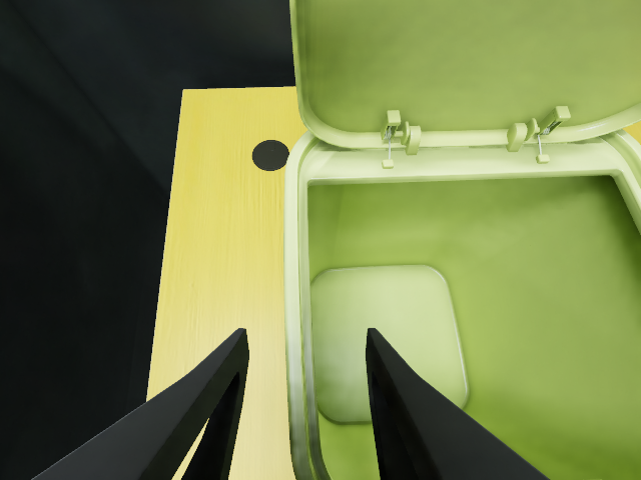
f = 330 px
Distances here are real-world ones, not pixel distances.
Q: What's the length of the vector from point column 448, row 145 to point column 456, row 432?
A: 17.0 cm
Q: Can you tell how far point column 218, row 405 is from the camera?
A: 10.5 cm
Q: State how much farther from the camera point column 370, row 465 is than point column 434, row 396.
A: 16.2 cm
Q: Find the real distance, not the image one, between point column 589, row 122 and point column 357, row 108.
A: 14.1 cm
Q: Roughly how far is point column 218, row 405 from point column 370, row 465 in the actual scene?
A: 18.5 cm
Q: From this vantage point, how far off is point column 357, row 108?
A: 17.4 cm
